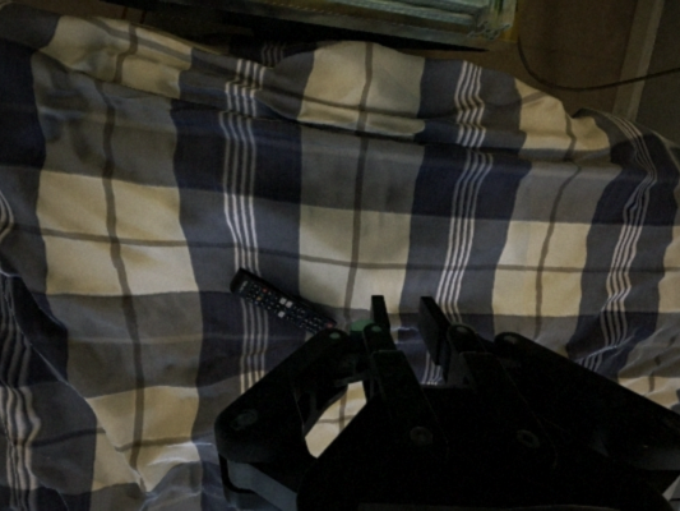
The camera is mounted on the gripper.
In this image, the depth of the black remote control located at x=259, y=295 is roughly 16.4 in.
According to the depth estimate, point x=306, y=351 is 4.2 in from the camera.
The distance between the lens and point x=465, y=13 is 13.1 in.
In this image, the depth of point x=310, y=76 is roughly 14.9 in.
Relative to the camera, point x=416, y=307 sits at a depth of 17.3 in.
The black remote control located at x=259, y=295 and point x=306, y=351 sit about 12.9 in from each other.
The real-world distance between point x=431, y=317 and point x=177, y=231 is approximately 14.2 in.
